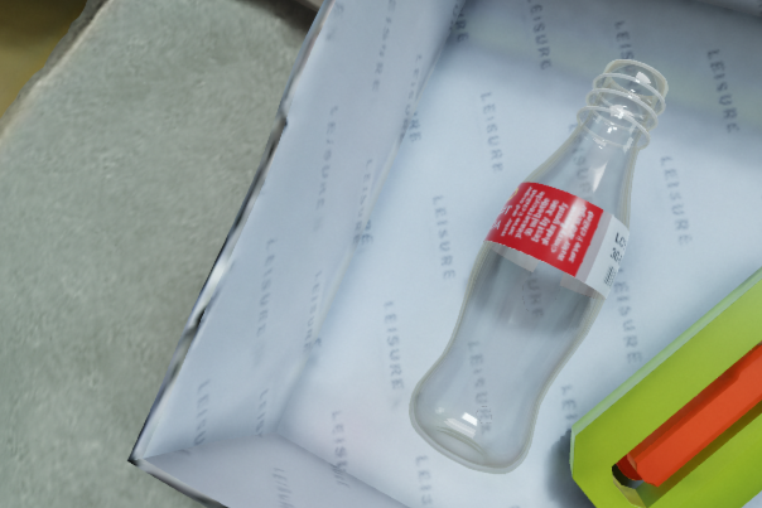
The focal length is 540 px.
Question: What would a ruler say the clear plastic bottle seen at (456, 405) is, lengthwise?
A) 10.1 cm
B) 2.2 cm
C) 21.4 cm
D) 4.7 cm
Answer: A

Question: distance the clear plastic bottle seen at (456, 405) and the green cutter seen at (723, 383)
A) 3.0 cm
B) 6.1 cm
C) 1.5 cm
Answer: B

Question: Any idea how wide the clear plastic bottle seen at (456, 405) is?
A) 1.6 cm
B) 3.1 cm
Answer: B

